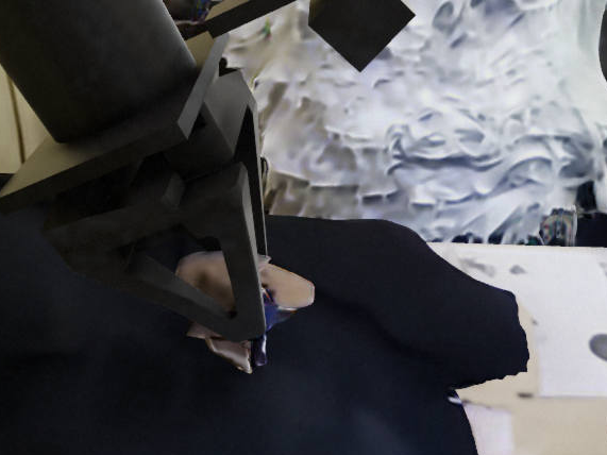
Question: Say the depth of the point at <603, 205>. Give it in inches.
Answer: 29.0

Question: Checking: how far is the point at <24, 223> from my camera right now? Give it in inches.
Answer: 14.7

Question: Looking at this photo, is the point at <167, 115> or the point at <308, 437> farther from where the picture was taken?
Answer: point at <308, 437>

